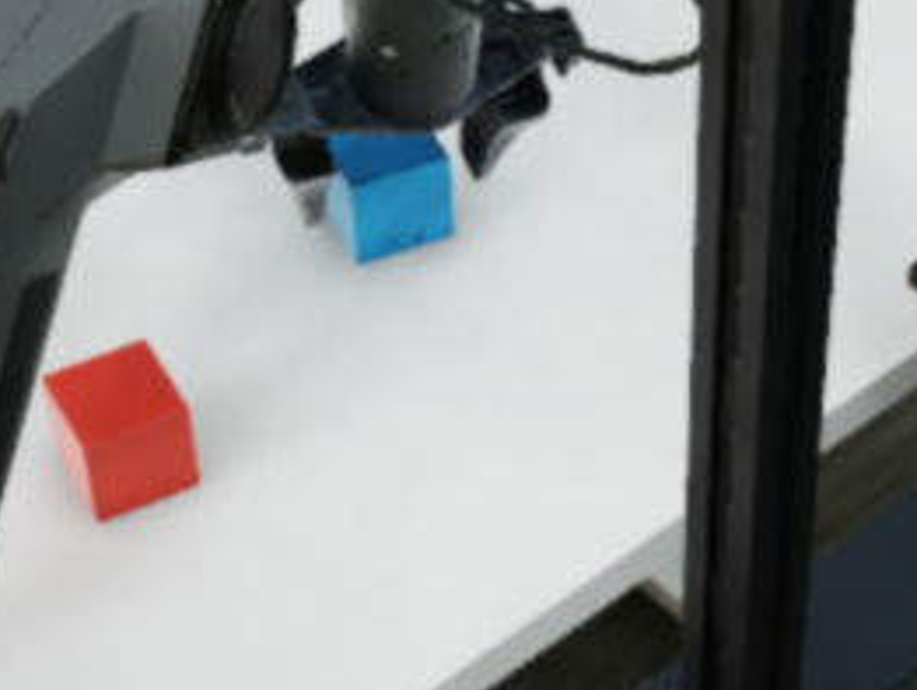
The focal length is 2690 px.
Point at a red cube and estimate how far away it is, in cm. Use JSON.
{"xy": [152, 460], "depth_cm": 115.7}
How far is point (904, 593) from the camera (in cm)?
104.1
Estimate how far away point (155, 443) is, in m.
1.15
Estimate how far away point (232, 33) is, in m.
0.82
